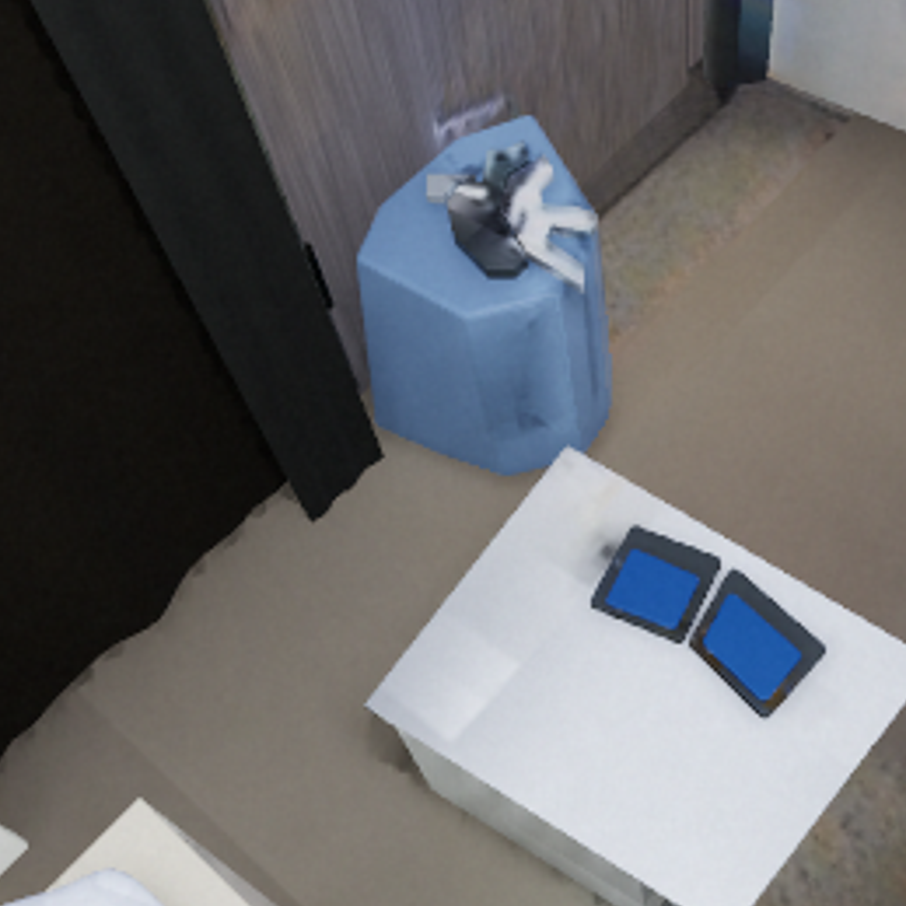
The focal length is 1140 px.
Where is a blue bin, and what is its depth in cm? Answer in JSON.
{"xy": [466, 400], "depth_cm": 173.6}
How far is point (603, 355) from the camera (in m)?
1.779
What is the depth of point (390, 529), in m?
1.870
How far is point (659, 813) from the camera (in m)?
1.272
